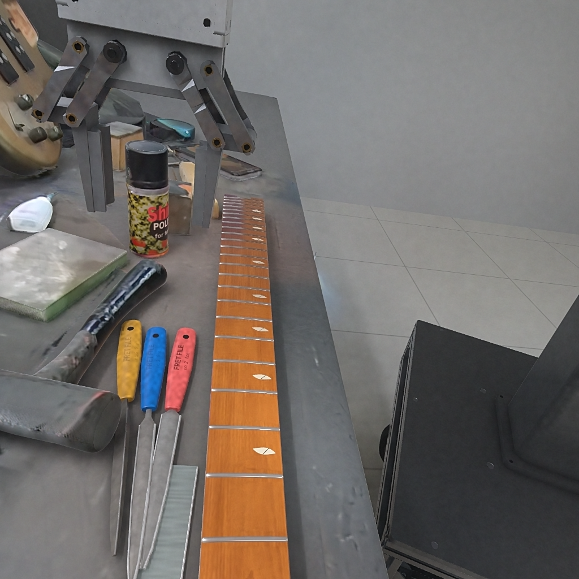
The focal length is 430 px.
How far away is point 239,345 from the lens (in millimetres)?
328

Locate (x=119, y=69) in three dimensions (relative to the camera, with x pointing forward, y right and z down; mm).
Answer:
(251, -101, -130)

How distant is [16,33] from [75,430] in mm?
664

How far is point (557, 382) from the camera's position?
0.66 m

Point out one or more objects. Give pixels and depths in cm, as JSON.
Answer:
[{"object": "mallet", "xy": [84, 410], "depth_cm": 24.2}, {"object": "teal tin", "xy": [175, 130], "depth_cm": 83.1}, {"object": "blue handled file", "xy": [154, 340], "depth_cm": 34.5}]

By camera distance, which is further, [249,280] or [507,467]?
[507,467]

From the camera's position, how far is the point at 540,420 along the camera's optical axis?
674 mm

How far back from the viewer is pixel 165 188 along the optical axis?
434 mm

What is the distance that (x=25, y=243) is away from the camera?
42.3 cm

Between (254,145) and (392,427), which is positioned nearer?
(254,145)

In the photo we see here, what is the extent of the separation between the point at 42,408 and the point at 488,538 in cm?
62.1

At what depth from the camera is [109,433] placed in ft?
0.84

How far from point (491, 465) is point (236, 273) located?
0.58 m

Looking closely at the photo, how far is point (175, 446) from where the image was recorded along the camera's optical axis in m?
0.27

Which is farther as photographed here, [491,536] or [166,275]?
[491,536]

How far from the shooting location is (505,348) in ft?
3.29

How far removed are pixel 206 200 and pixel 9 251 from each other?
23.7 centimetres

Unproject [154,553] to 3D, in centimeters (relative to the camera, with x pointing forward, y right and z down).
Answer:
(21.9, -7.0, 13.6)
